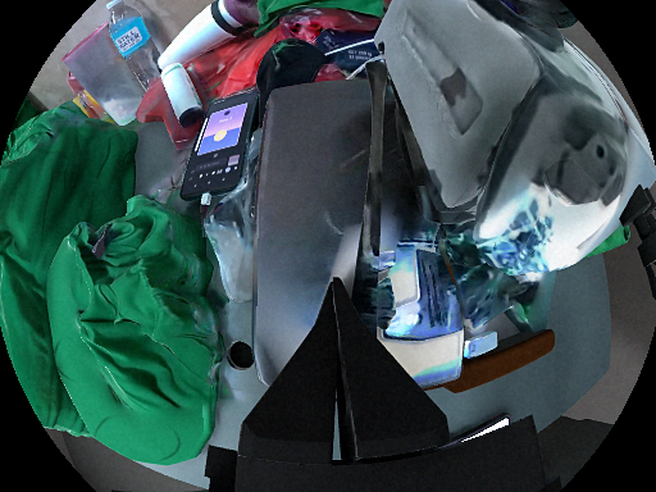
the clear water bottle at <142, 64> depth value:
214 millimeters
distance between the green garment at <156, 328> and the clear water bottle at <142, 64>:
417 millimeters
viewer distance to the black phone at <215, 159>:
219 millimeters
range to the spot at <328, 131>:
148 millimeters
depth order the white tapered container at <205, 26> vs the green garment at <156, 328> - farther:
the white tapered container
